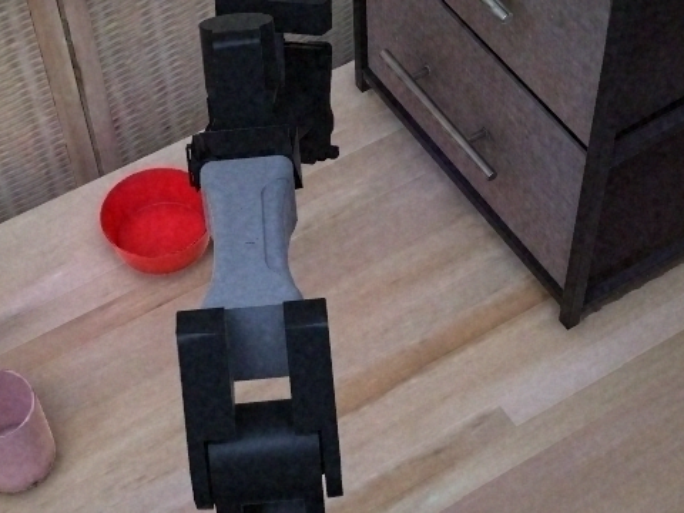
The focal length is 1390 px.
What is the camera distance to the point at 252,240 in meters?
0.893

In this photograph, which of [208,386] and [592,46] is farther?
[592,46]

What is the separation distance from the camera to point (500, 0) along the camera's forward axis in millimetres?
1192

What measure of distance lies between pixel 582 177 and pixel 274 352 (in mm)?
456

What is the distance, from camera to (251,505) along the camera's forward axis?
34.36 inches

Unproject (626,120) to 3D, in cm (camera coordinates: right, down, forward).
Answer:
(24.1, -11.5, 118.1)

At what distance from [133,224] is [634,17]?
62.8 cm

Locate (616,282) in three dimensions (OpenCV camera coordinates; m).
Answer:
(0.269, 0.026, 1.370)

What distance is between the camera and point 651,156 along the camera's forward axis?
49.26 inches

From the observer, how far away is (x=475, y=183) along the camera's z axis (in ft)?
4.673

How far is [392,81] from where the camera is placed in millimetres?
1496

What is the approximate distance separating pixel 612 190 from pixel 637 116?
0.302 ft

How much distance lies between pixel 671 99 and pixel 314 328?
0.518 meters

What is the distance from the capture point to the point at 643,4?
42.10 inches

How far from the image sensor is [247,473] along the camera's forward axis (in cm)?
82.6

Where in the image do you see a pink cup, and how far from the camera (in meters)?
(12,433), 1.207 meters

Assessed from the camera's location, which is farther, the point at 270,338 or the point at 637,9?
the point at 637,9

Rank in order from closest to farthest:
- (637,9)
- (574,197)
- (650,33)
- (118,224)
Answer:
(637,9) → (650,33) → (574,197) → (118,224)

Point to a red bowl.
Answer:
[153, 228]
